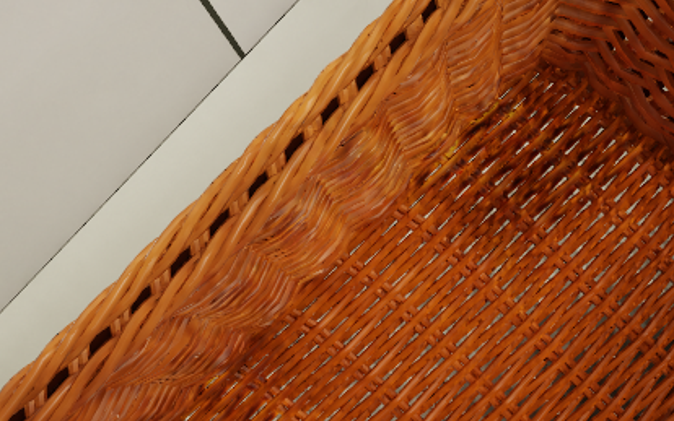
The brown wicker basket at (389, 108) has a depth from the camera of 22.9 centimeters.
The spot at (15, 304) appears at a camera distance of 44.7 centimeters.
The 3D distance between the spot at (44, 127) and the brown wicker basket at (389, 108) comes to 24.1 centimeters.
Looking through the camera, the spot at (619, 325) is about 29.3 centimeters away.
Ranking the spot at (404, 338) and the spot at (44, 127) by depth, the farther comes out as the spot at (44, 127).
